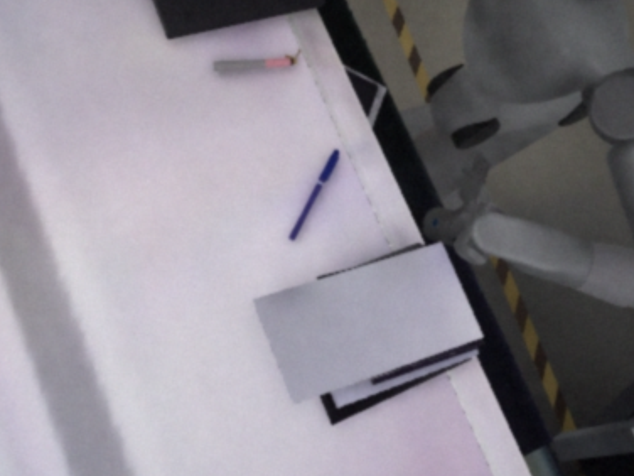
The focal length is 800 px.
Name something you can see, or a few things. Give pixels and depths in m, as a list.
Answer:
- blue pen (314,194): 1.056 m
- flat rectangular slab (346,394): 0.964 m
- grey pink pen (238,64): 1.085 m

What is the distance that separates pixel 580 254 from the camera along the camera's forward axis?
47.43 inches

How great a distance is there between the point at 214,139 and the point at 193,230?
13.1 centimetres

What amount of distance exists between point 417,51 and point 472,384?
1910 millimetres

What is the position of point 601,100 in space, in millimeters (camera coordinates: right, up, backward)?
(449, 217, -1256)

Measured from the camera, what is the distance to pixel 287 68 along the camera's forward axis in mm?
1117

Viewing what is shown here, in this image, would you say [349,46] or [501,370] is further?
[349,46]

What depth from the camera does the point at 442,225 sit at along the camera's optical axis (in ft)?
4.207

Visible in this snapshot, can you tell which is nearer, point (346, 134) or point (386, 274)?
point (386, 274)

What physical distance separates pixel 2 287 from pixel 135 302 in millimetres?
152

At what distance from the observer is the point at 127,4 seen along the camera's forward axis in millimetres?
1087

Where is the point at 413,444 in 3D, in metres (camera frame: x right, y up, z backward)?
(0.121, -0.258, -0.993)

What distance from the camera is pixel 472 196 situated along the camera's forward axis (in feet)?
4.342

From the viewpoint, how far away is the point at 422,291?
99.6cm

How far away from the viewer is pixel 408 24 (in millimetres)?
2780

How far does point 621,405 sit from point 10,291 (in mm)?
1330

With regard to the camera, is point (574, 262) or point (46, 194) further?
point (574, 262)

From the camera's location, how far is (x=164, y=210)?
3.313 feet
